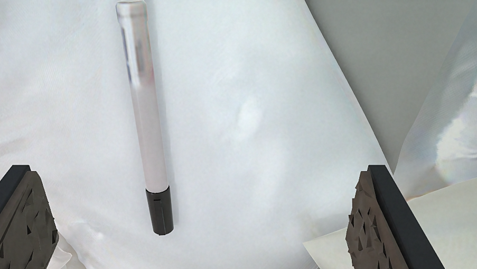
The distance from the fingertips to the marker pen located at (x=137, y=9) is 144 mm.
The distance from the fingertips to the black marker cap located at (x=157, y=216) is 173 mm.
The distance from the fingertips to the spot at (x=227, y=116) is 156 mm.
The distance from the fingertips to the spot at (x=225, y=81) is 152 mm.
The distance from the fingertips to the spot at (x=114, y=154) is 174 mm.
